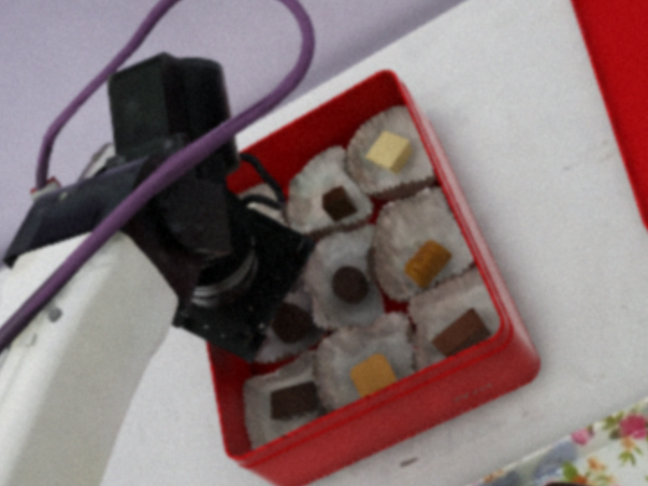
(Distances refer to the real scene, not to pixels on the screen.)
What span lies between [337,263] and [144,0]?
260mm

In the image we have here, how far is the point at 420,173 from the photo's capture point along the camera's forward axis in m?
0.703

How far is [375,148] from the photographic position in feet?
2.351

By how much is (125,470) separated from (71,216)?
1.166 ft

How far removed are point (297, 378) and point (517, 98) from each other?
0.877 feet

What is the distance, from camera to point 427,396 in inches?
22.45

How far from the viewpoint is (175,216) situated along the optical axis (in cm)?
41.1

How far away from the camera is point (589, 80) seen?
674 millimetres

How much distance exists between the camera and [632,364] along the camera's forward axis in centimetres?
56.2

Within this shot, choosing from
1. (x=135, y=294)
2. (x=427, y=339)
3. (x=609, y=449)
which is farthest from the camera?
(x=427, y=339)

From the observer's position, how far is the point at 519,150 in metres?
0.674

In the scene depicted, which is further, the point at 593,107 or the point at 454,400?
the point at 593,107

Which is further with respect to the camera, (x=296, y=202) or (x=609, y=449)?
(x=296, y=202)

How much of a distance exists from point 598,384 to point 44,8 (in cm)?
48.7

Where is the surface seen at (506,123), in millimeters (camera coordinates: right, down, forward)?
(137, -90, 691)

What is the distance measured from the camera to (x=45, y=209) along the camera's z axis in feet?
1.380

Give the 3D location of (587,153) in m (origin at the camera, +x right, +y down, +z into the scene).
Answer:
(0.183, -0.063, 0.645)
